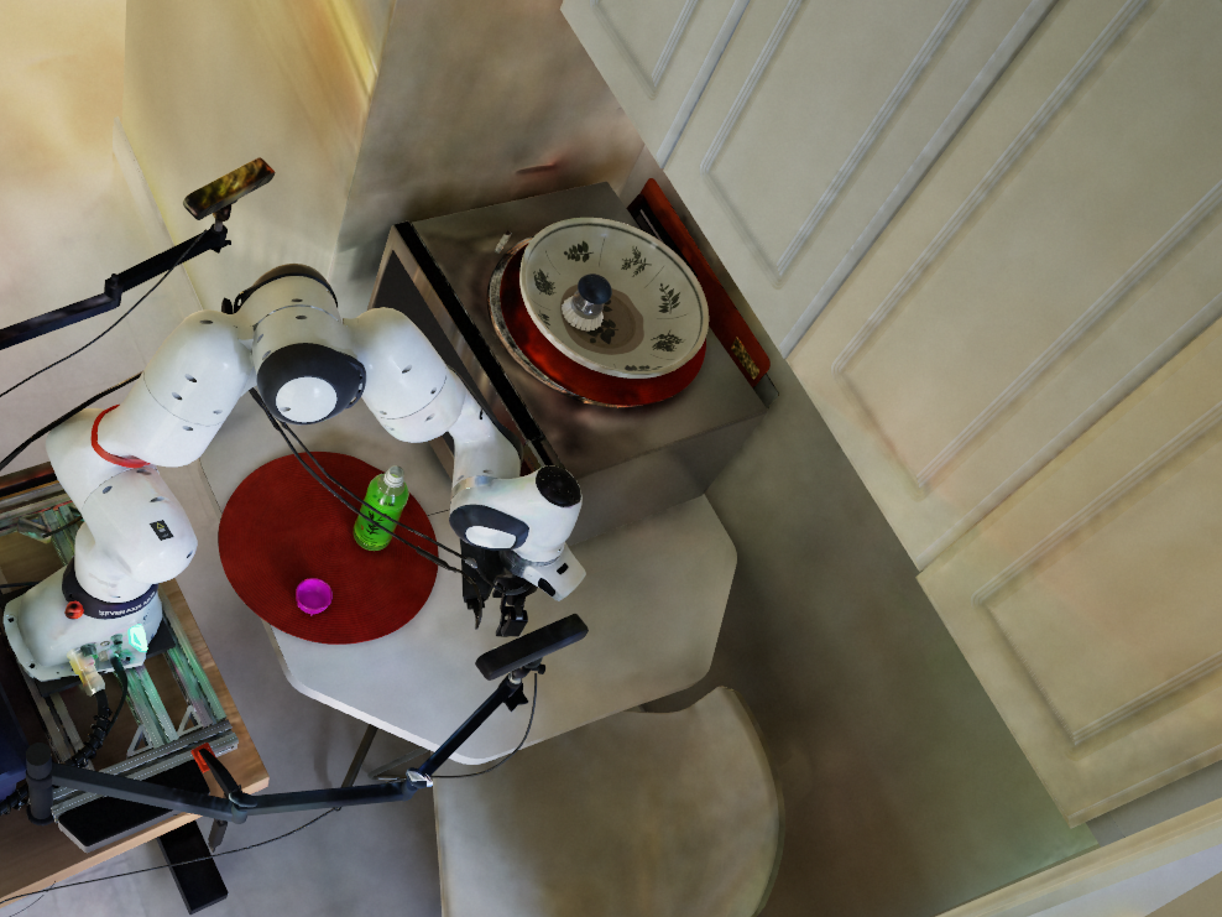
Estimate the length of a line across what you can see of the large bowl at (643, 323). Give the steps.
Physical size ≈ 33.0 cm
Opposite edges: (524, 253), (703, 343)
Size in pixels = √((703 − 524)² + (343 − 253)²) = 200 px
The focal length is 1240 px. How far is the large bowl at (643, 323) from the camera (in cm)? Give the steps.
Distance from the camera = focal length × physical size / size in pixels = 1240 × 33.0 / 200 = 204.6 cm
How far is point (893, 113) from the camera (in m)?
1.384
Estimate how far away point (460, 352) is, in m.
2.038
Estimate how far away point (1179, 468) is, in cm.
118.6
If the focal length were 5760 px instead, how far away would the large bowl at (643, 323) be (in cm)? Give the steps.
Distance from the camera = focal length × physical size / size in pixels = 5760 × 33.0 / 200 = 950.4 cm
